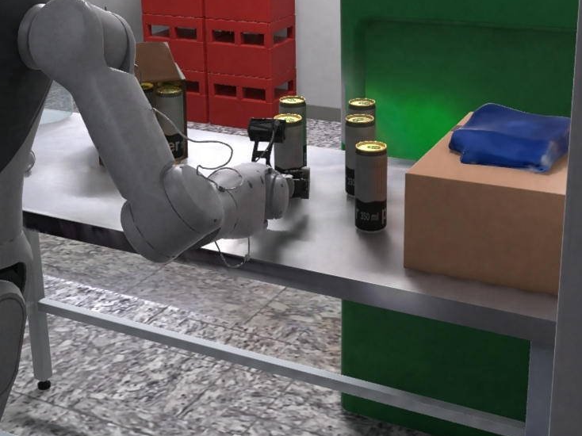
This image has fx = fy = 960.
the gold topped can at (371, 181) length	0.5 feet
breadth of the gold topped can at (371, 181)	0.2 feet
